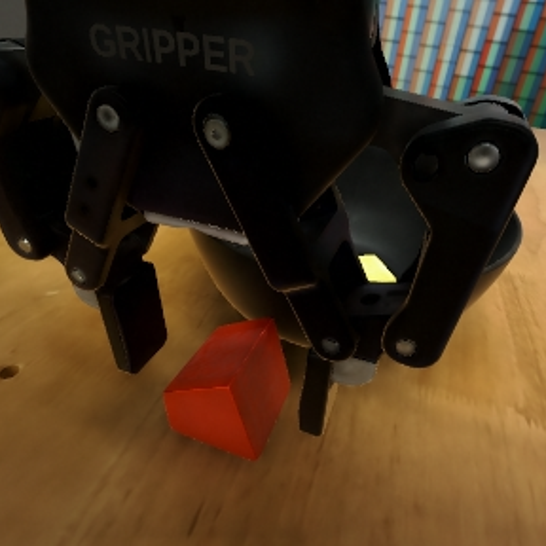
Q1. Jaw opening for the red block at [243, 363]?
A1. 43 mm or so.

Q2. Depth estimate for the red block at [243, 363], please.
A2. Close to 144 mm.

